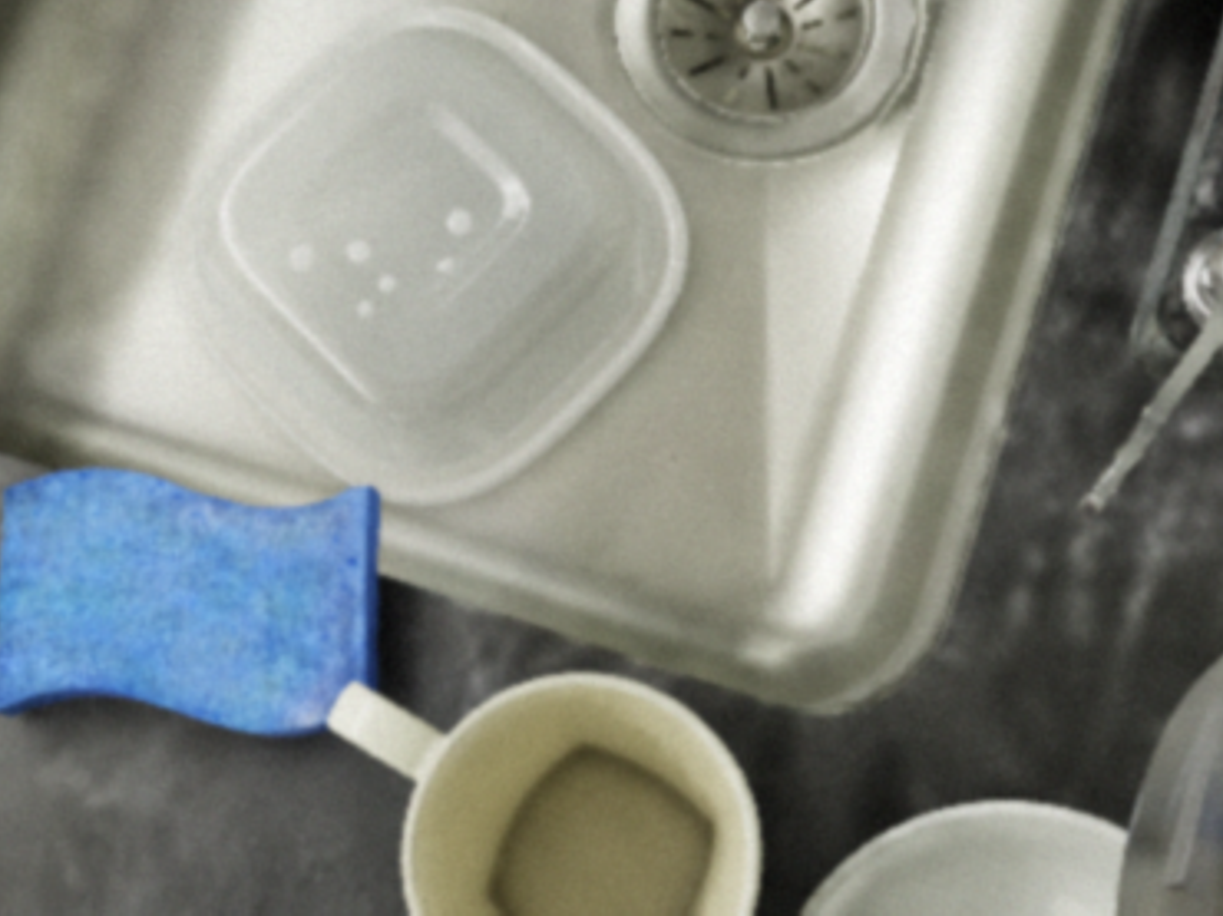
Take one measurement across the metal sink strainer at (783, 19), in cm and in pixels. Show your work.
True size ≈ 8.2 cm
Edges: (658, 19), (869, 19)
Size in pixels = 869 - 658 = 211 px
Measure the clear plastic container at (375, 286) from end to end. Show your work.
True size ≈ 17.6 cm
Edges: (267, 416), (591, 92)
Size in pixels = √((591 - 267)² + (416 - 92)²) = 458 px
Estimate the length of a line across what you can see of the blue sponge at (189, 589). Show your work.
True size ≈ 6.7 cm
Edges: (181, 713), (196, 493)
Size in pixels = √((196 - 181)² + (713 - 493)²) = 221 px
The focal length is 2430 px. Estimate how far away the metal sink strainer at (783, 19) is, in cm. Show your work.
Distance = focal length · true size / size in pixels = 2430 · 8.2 / 211 = 94.4 cm
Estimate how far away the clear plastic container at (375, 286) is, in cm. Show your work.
Distance = focal length · true size / size in pixels = 2430 · 17.6 / 458 = 93.4 cm
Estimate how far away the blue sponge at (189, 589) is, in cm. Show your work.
Distance = focal length · true size / size in pixels = 2430 · 6.7 / 221 = 73.7 cm
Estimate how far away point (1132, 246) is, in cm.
75.9
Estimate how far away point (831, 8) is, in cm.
96.0
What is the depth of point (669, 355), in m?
0.91
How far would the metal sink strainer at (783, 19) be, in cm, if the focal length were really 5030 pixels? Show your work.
Distance = focal length · true size / size in pixels = 5030 · 8.2 / 211 = 195.5 cm
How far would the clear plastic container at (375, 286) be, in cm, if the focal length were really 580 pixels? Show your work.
Distance = focal length · true size / size in pixels = 580 · 17.6 / 458 = 22.3 cm
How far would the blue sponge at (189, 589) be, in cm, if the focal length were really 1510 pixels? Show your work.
Distance = focal length · true size / size in pixels = 1510 · 6.7 / 221 = 45.8 cm
